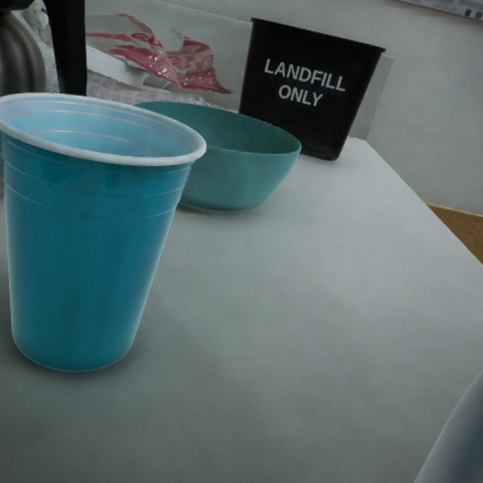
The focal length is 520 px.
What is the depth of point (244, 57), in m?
0.928
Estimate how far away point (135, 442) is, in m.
0.223
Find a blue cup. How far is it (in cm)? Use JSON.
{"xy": [117, 209], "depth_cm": 20.7}
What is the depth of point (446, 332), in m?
0.373
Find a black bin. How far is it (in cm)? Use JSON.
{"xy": [305, 75], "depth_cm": 71.7}
